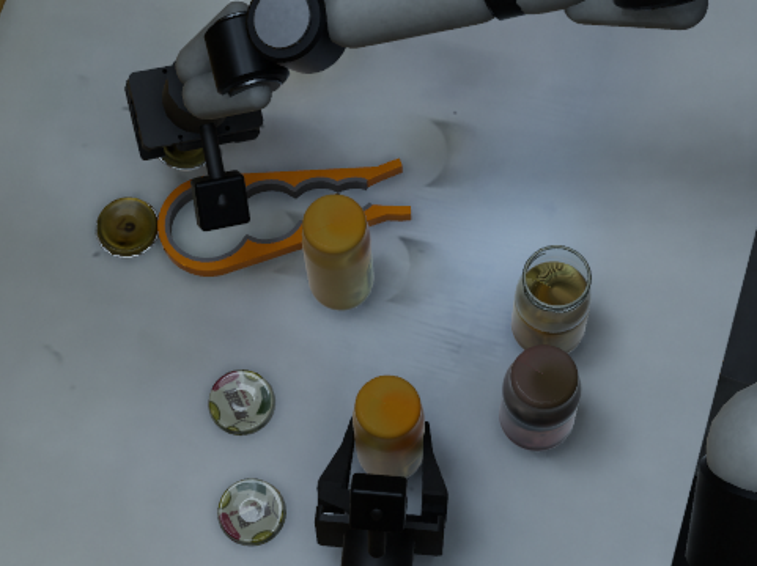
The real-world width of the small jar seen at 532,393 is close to 6 centimeters.
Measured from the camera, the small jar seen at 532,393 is 144 centimeters away.
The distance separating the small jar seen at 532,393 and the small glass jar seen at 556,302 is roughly 9 centimeters.
